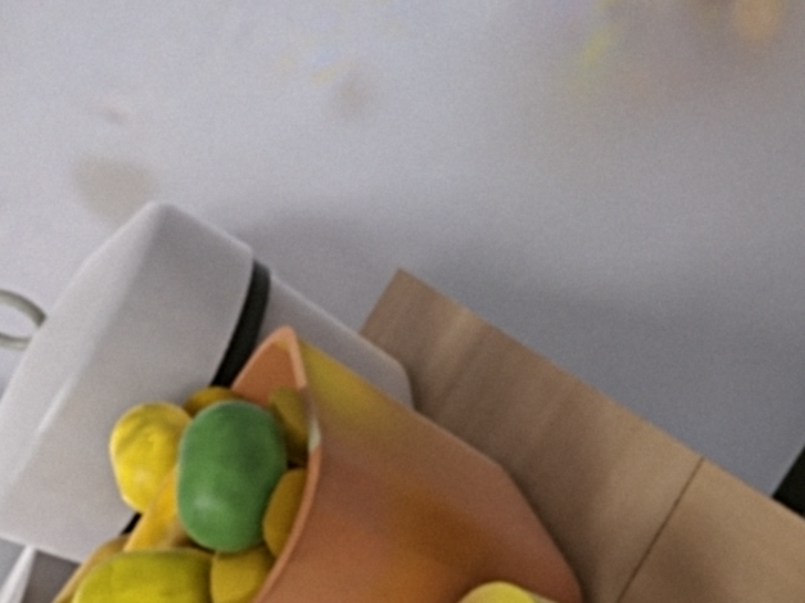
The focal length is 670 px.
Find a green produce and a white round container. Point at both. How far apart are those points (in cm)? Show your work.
Green produce: at (250, 447), depth ≈ 23.6 cm
White round container: at (189, 299), depth ≈ 41.0 cm
Gap in the image plane ≈ 9.2 cm
Depth gap = 41.0 − 23.6 = 17.4 cm
Straight-line distance = √(gap in the image plane² + depth gap²) = √(9.2² + 17.4²) = 19.7 cm
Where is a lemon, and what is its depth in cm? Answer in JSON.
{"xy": [169, 602], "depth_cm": 22.9}
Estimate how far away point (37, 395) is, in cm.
37.6
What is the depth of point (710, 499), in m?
0.289
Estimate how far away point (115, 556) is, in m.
0.241
